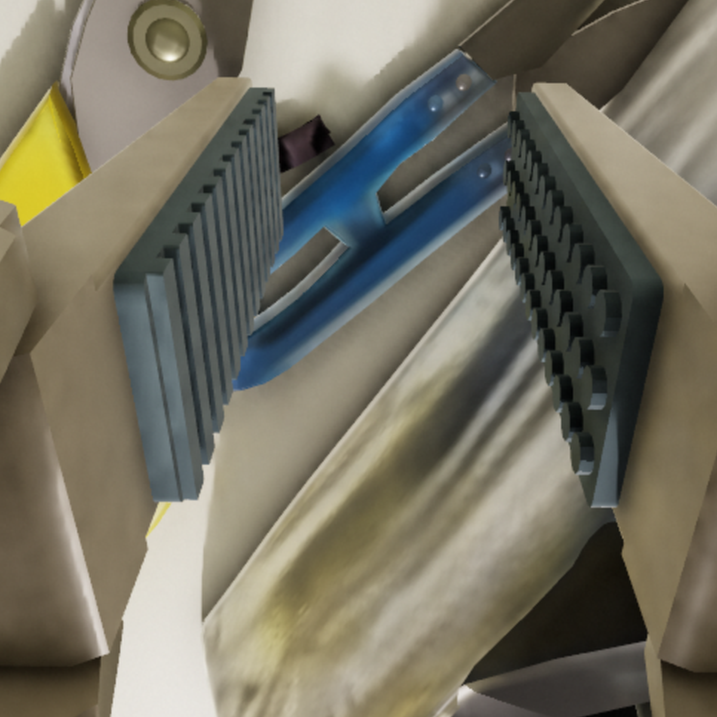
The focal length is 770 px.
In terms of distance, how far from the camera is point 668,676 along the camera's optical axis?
0.048 metres

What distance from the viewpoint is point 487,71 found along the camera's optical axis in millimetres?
118

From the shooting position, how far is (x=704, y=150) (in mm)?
106

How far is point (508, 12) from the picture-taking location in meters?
0.114

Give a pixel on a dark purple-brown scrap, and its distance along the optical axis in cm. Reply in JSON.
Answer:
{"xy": [312, 140], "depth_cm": 12.0}

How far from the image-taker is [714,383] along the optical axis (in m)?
0.040

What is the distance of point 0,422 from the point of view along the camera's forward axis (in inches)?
1.54

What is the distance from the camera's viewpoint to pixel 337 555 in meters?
0.135

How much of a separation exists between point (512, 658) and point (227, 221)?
6.6 cm

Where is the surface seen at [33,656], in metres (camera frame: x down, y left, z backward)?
(0.018, 0.020, -0.048)

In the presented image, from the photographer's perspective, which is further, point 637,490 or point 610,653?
point 610,653

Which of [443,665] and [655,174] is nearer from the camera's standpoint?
[655,174]

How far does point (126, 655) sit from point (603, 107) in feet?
0.473

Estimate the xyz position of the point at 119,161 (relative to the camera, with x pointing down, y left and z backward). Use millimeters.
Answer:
(-17, 20, -66)

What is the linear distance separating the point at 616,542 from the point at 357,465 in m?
0.058

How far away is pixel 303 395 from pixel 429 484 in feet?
0.112

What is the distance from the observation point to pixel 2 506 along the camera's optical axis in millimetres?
42

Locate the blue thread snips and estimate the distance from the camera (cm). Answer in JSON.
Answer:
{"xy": [407, 227], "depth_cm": 12.7}

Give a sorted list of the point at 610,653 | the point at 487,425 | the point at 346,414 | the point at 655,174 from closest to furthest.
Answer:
the point at 655,174 → the point at 610,653 → the point at 487,425 → the point at 346,414
